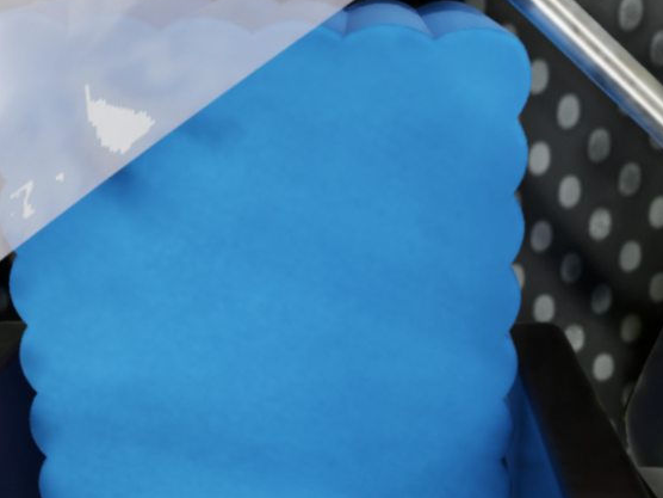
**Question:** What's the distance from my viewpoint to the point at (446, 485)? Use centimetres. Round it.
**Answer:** 8 centimetres

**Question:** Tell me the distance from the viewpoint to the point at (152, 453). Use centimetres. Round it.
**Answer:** 8 centimetres

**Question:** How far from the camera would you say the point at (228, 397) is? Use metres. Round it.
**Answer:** 0.08 metres

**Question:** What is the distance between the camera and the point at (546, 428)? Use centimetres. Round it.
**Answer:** 7 centimetres

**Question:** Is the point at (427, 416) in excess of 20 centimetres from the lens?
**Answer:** Nope

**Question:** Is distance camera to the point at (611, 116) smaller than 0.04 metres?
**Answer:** Nope

